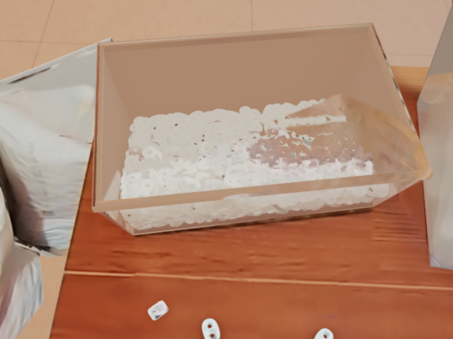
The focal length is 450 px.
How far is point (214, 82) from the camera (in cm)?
51.6
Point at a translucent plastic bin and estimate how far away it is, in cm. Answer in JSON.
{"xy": [200, 67], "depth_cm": 49.7}
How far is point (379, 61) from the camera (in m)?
0.460
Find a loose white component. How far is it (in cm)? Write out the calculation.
Position in the image: (156, 311)
Opposite edges: (150, 315), (166, 305)
Apparent size = sqrt((166 - 150)**2 + (315 - 305)**2) = 19 px
True size ~ 1.8 cm
Depth = focal length * true size / apparent size = 450 * 1.8 / 19 = 42.6 cm
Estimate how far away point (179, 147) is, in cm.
48.7
